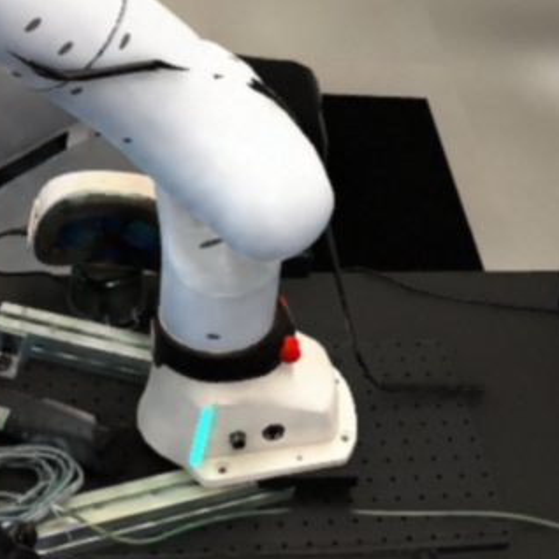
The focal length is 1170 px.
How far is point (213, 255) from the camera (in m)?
1.04
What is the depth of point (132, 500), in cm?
112.6
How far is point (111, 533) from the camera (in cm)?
109.1
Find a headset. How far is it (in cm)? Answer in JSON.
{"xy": [99, 199], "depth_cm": 129.1}
